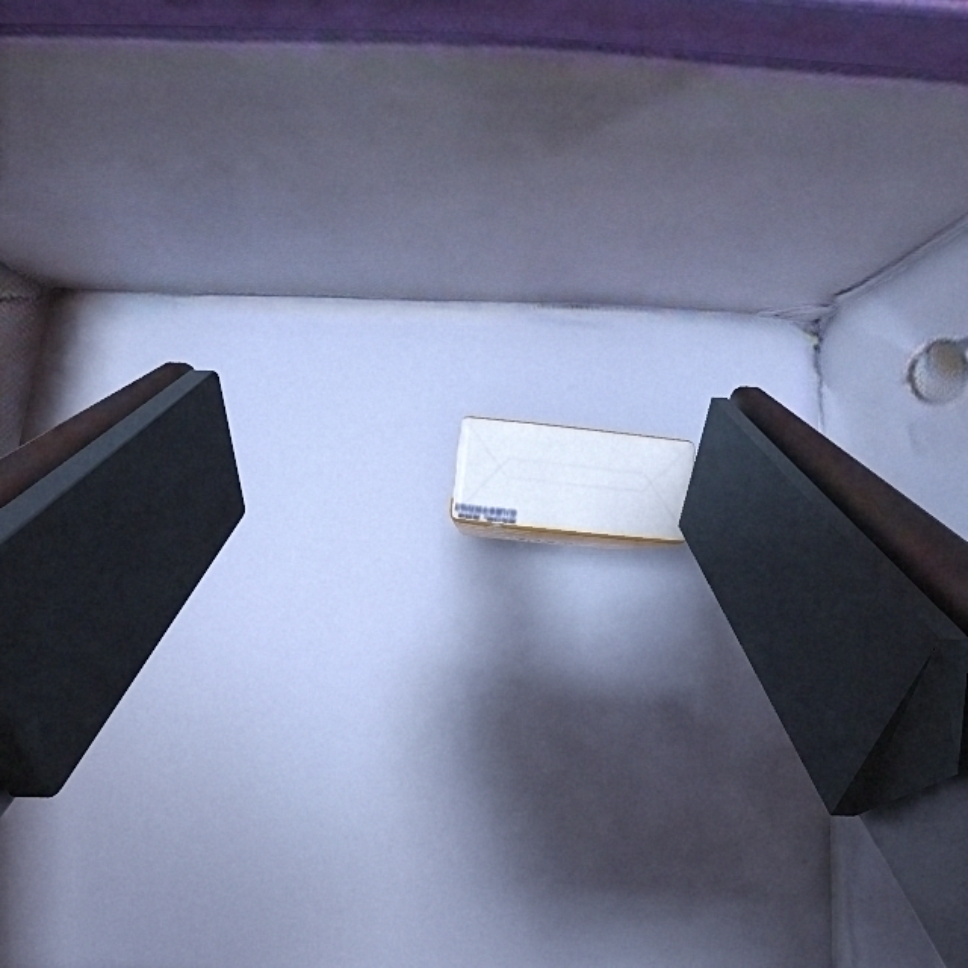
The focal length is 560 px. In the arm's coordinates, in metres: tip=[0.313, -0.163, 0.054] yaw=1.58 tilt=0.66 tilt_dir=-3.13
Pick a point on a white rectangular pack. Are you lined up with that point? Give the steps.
White rectangular pack: pixel (522, 496)
Going straight down, the gripper lands at: (465, 490)
Offset right in the image ≈ 0.012 m
Offset up in the image ≈ -0.001 m
Image right, in the arm's axes = (cos(yaw), sin(yaw)) = (cos(1.58), sin(1.58)) = (-0.009, 1.000)
Image up, in the arm's axes = (-sin(yaw), cos(yaw)) = (-1.000, -0.009)
Move = offset right · image right + offset up · image up = 0.012 · (-0.009, 1.000) + (-0.001) · (-1.000, -0.009) = (0.001, 0.012) m
Target = tip + move = (0.313, -0.163) + (0.001, 0.012) = (0.314, -0.151) m
Distance to move = √(0.001² + 0.012²) = 0.012 m
Lined up (within 0.02 m)? 0.012 < 0.02, so yes
